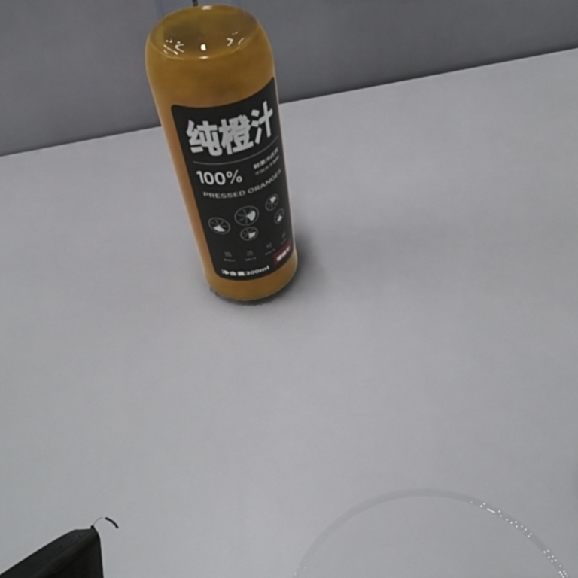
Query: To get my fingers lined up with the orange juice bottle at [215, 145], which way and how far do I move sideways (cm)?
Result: Left 6.1 cm.
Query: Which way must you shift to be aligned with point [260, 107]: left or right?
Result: Left.
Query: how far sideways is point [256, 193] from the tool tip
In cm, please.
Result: Left 4.8 cm.
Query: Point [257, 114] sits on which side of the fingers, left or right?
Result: Left.
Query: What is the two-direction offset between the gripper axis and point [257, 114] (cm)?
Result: Left 4.3 cm, up 9.5 cm.
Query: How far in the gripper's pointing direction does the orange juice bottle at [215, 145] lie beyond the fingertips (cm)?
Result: About 16.5 cm.
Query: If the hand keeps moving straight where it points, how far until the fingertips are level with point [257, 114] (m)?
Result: About 0.167 m.
